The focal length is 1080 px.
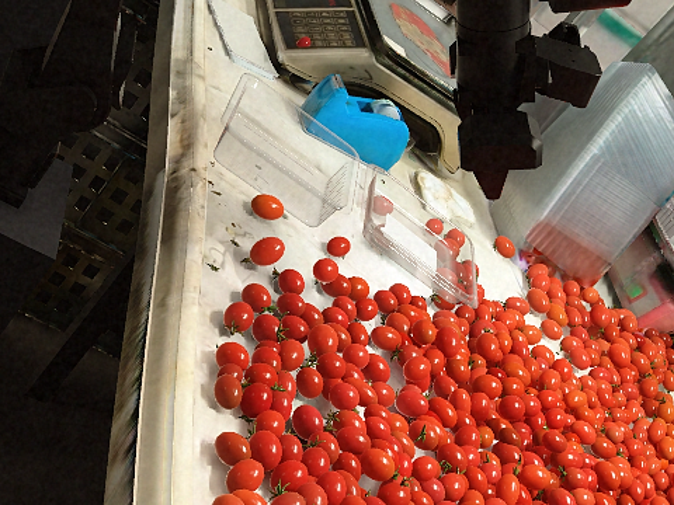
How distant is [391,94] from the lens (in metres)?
1.459

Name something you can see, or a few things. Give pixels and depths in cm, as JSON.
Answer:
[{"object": "clear plastic container", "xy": [270, 126], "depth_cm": 126.6}, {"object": "cherry tomato", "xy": [256, 298], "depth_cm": 96.2}]

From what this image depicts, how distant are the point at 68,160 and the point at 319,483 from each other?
1180mm

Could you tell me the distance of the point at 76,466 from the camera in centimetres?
184.7

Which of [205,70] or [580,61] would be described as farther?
[205,70]

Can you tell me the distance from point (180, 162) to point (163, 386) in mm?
328

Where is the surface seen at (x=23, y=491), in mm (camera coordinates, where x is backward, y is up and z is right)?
(-1737, -383, -502)

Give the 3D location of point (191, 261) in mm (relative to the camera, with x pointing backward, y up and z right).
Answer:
(-949, -8, -127)

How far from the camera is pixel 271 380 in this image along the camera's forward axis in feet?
2.864

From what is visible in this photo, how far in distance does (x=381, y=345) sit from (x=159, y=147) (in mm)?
305

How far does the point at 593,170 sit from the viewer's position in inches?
56.68

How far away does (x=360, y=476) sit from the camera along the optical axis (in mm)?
869

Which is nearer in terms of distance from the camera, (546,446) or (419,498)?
(419,498)

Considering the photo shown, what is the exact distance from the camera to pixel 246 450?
79.2cm

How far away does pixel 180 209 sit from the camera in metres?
1.015

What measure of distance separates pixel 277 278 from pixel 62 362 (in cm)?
92.4

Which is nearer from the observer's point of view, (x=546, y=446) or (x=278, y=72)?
(x=546, y=446)

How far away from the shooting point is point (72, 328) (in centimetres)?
183.8
